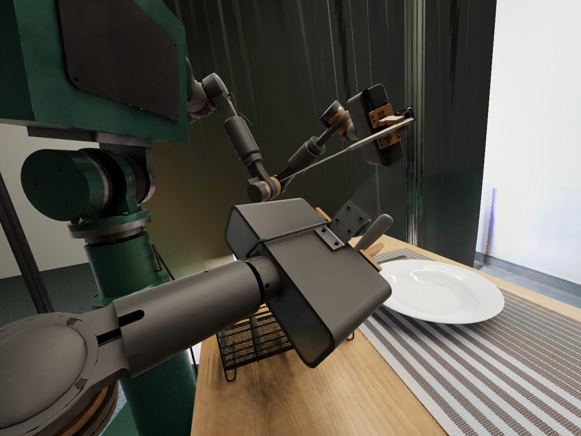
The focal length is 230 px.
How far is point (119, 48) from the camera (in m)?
0.328
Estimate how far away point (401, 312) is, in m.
0.351
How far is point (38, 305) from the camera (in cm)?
109.0
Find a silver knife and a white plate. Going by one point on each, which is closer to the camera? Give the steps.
Silver knife: at (390, 130), depth ≈ 34.1 cm
White plate: at (448, 299), depth ≈ 41.1 cm
Comparison: 34.1 < 41.1
Closer to the camera: silver knife
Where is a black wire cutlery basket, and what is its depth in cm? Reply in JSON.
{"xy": [251, 360], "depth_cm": 30.7}
